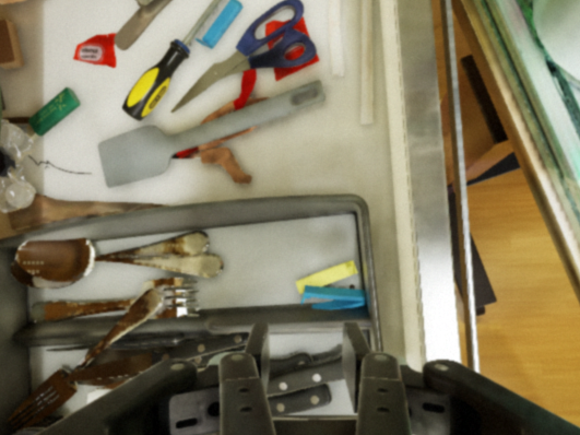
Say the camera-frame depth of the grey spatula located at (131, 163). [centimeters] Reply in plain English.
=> Along the camera's viewing axis, the grey spatula located at (131, 163) is 43.2 centimeters out.
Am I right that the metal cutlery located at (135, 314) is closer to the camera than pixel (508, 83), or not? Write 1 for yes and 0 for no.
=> 0
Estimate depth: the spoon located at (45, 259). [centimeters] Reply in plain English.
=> Along the camera's viewing axis, the spoon located at (45, 259) is 43.0 centimeters out.
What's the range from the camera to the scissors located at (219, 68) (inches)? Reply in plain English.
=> The depth of the scissors located at (219, 68) is 16.7 inches.
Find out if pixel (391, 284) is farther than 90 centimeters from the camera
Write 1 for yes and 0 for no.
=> 0
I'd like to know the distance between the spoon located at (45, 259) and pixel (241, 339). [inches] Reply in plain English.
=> The vector from the spoon located at (45, 259) to pixel (241, 339) has a length of 9.3 inches.
